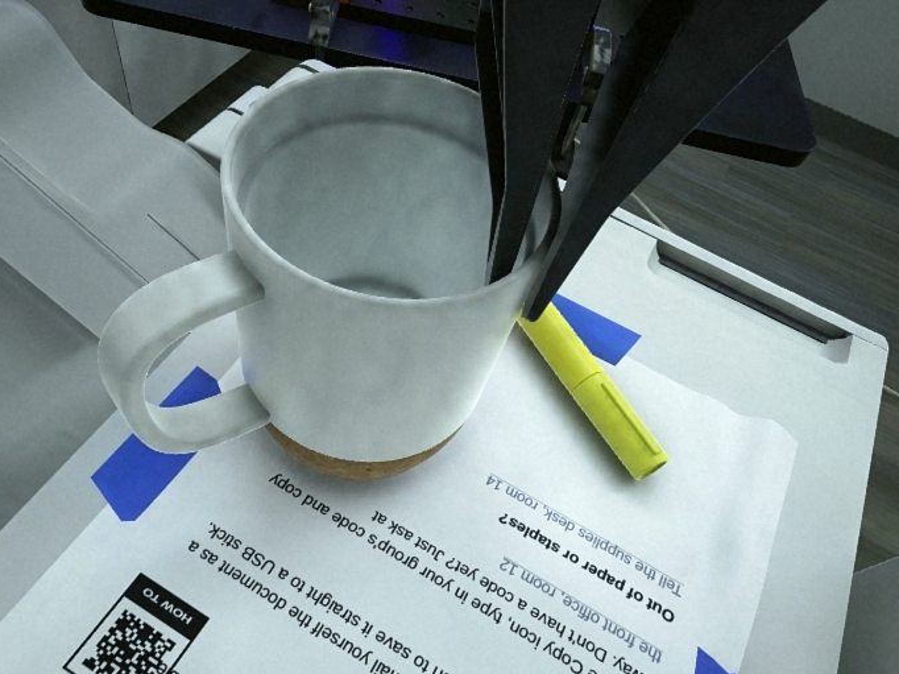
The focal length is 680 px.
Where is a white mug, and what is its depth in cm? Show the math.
Location: (314, 177)
Edges: (247, 432), (469, 88)
Span in pixels = sqrt((469 - 247)^2 + (432 - 88)^2) = 409 px
Actual span ≈ 12.3 cm
Depth = focal length * actual span / span in pixels = 680 * 12.3 / 409 = 20.4 cm
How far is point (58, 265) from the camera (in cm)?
35.0
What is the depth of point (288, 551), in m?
0.238
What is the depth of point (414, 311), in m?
0.154
